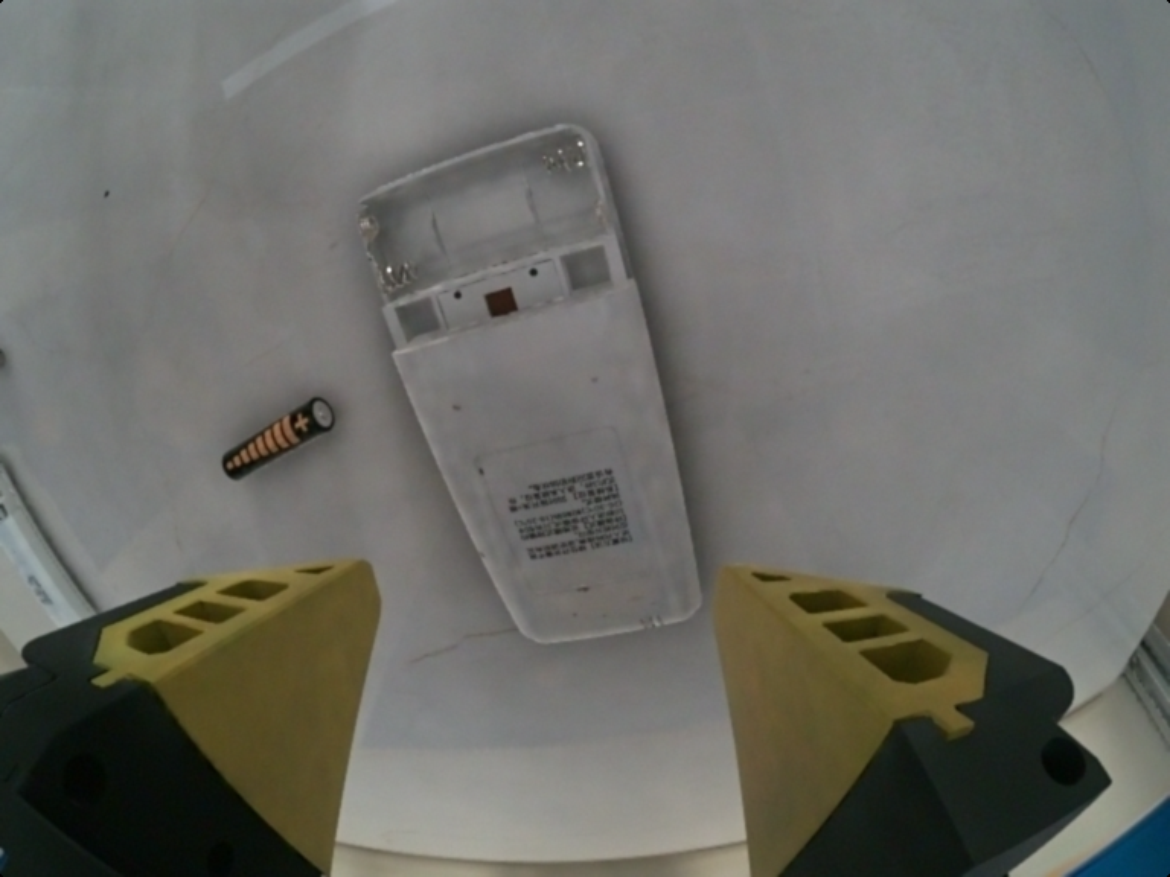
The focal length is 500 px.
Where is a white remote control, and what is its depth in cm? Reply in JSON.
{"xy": [485, 235], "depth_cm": 9.9}
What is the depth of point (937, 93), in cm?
8.2
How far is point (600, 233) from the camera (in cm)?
9.6
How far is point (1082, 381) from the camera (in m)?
0.113
